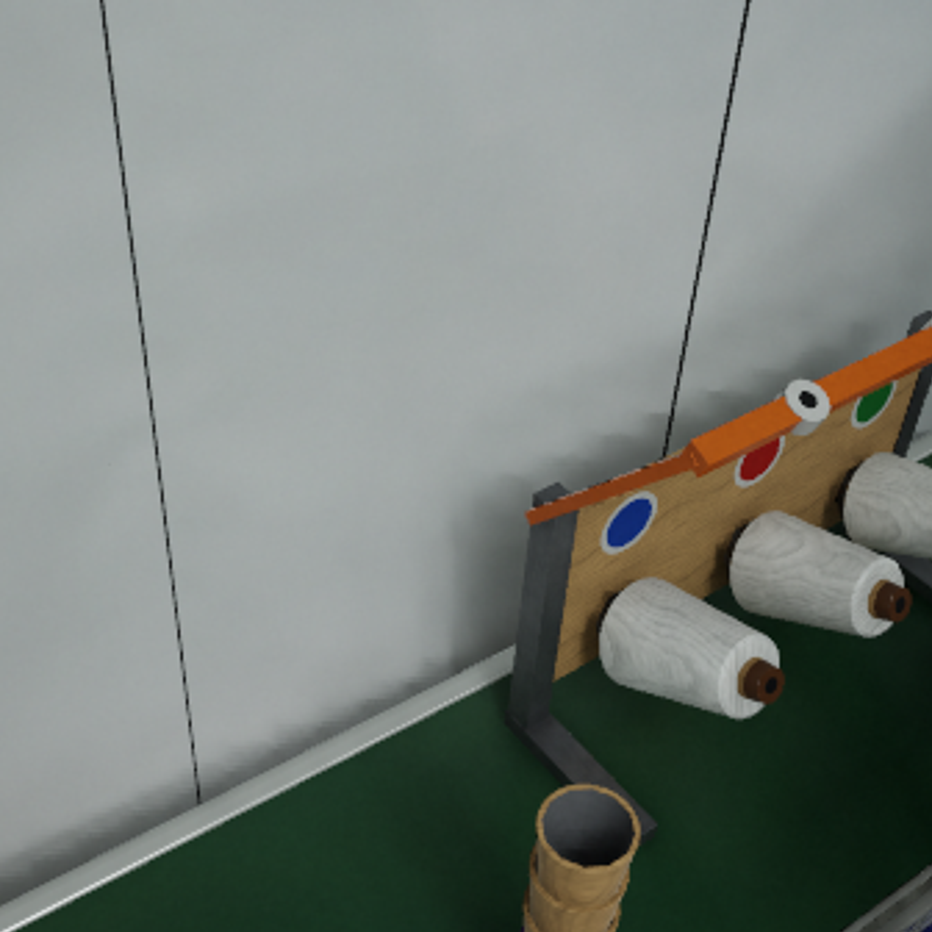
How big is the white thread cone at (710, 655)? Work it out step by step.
Actual size: about 12.7 cm
Endpoints: (604, 620), (784, 679)
Size in the image = sqrt((784 - 604)^2 + (679 - 620)^2) = 189 px
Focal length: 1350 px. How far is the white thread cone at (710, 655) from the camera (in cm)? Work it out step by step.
Distance = focal length * actual size / size in the image = 1350 * 12.7 / 189 = 90.7 cm
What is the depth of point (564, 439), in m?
1.01
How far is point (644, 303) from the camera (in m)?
0.97
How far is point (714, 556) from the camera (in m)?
1.00
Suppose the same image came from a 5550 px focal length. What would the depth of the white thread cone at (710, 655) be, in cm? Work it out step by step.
Distance = focal length * actual size / size in the image = 5550 * 12.7 / 189 = 372.9 cm
